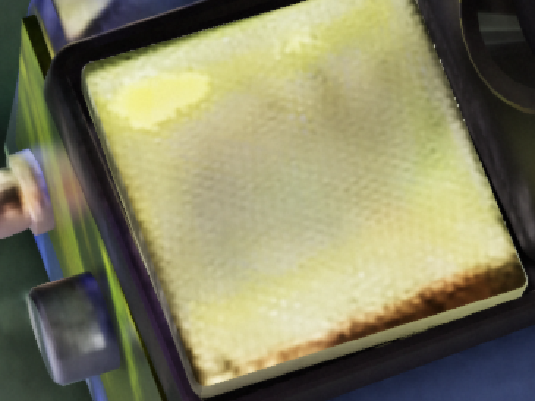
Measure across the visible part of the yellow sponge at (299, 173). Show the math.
Real size ≈ 7.3 cm
Opposite edges: (244, 19), (363, 347)
Size in pixels = √((363 - 244)² + (347 - 19)²) = 349 px
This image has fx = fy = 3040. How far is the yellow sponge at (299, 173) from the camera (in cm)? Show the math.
Distance = focal length · real size / size in pixels = 3040 · 7.3 / 349 = 63.6 cm
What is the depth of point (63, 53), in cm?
61.5
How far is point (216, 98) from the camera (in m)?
0.610
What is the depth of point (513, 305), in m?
0.609
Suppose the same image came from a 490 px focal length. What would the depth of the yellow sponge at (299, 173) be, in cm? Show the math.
Distance = focal length · real size / size in pixels = 490 · 7.3 / 349 = 10.2 cm
